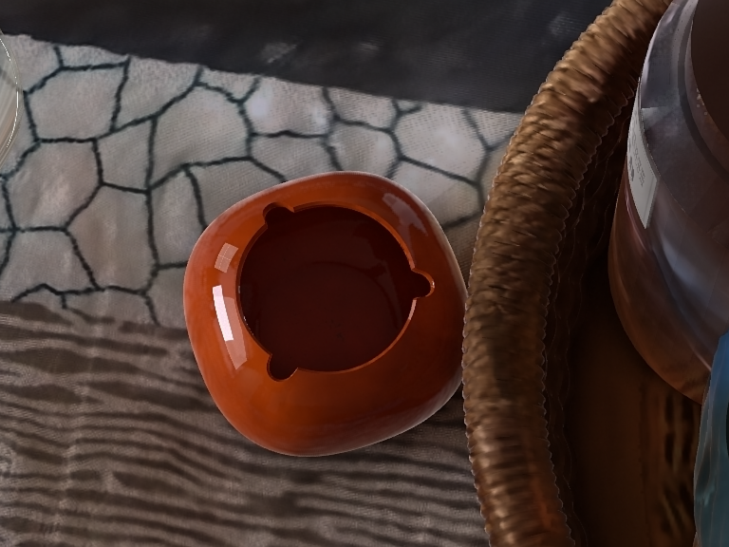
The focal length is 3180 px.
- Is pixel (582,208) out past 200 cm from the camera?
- no
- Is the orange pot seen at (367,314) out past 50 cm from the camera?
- yes
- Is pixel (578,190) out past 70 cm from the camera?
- yes
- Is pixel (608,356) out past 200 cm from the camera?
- no
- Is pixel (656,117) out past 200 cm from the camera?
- no
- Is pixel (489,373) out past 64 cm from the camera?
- yes
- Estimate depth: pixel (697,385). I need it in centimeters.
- Maybe 102.6 cm.
